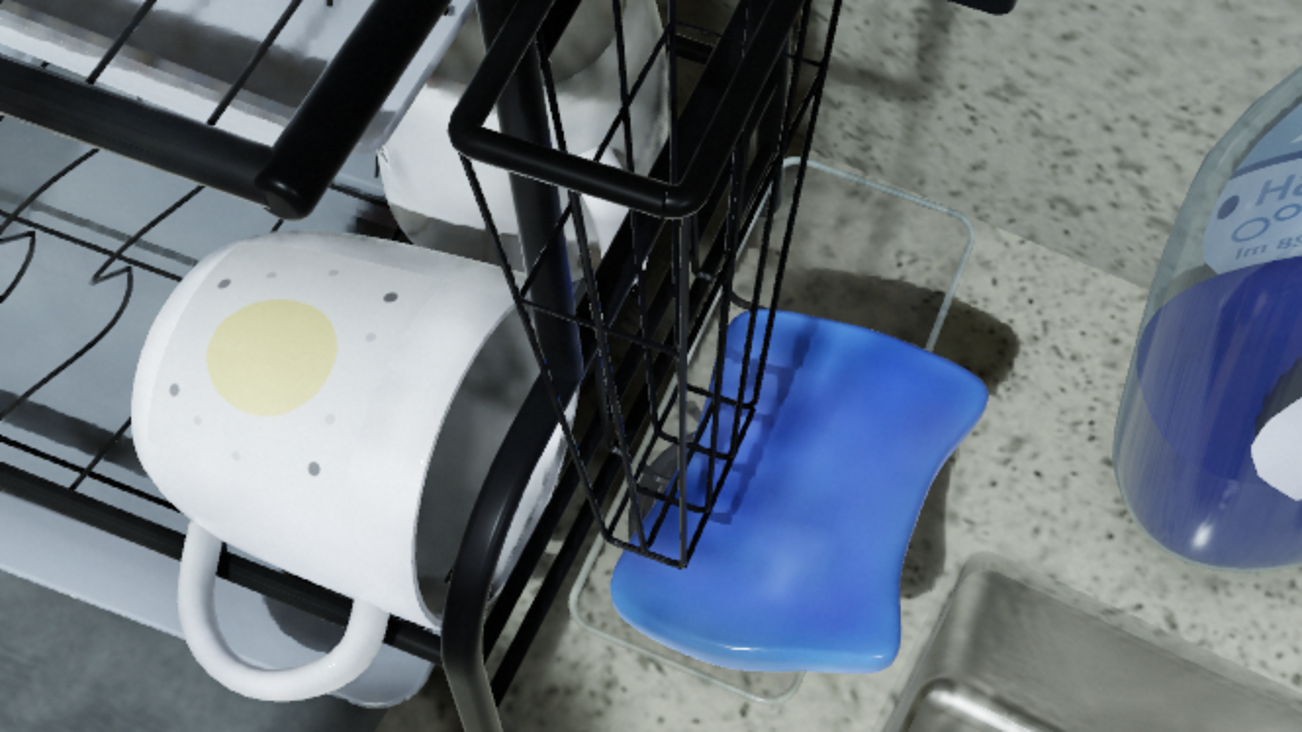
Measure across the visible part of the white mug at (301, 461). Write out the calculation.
True size ~ 13.0 cm
Opposite edges: (217, 678), (387, 241)
Size in pixels = sqrt((387 - 217)**2 + (678 - 241)**2) = 469 px
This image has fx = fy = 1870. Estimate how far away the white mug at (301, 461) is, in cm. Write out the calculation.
Distance from the camera = focal length * true size / size in pixels = 1870 * 13.0 / 469 = 51.8 cm
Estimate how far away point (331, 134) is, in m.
0.325
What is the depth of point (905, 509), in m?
0.563
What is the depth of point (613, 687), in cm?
61.8
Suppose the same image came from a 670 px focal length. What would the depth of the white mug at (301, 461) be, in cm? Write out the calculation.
Distance from the camera = focal length * true size / size in pixels = 670 * 13.0 / 469 = 18.6 cm
